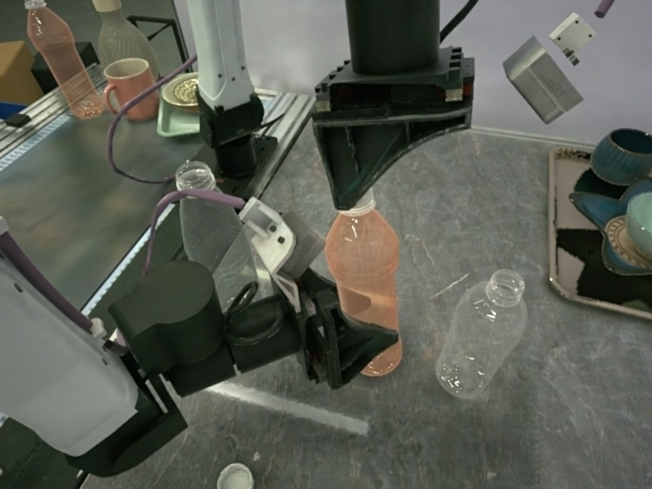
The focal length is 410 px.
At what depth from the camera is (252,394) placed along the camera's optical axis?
44.2 centimetres

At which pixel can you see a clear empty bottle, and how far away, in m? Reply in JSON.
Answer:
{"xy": [499, 311], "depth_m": 0.327}

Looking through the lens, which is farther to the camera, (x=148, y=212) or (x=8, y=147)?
(x=8, y=147)

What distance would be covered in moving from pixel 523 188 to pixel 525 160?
7.5 centimetres

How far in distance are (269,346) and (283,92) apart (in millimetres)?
687

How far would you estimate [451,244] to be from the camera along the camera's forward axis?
577 mm

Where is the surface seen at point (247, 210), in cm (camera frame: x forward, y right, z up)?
(31.6, -6.1, 2.7)

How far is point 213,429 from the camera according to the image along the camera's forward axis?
419 millimetres

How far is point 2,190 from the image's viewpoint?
0.686 metres

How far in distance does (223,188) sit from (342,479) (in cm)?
44.1

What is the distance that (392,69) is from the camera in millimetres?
245

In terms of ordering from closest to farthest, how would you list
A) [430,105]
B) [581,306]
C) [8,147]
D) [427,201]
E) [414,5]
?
1. [414,5]
2. [430,105]
3. [581,306]
4. [427,201]
5. [8,147]

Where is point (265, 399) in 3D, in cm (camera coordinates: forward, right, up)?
(43.8, -6.6, -16.7)

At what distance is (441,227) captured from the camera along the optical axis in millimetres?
600

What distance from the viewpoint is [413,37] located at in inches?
9.28

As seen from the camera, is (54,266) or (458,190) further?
(458,190)

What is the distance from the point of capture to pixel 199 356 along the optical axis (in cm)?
30.2

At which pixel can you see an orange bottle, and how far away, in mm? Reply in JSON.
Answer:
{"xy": [60, 37], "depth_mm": 711}

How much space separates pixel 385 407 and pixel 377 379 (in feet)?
0.100
